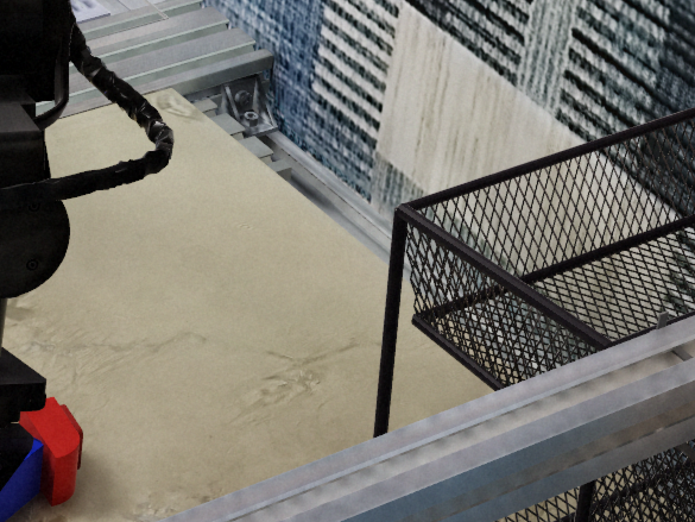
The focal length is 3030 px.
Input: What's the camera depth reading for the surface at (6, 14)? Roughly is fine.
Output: 130 centimeters
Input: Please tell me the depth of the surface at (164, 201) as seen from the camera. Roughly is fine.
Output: 180 centimeters
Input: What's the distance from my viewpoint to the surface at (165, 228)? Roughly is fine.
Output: 178 centimeters
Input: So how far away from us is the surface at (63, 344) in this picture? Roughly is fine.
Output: 167 centimeters
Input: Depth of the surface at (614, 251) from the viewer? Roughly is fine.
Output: 123 centimeters
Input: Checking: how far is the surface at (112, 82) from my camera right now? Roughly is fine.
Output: 133 centimeters
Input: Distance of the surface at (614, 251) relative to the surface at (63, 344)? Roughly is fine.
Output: 52 centimeters
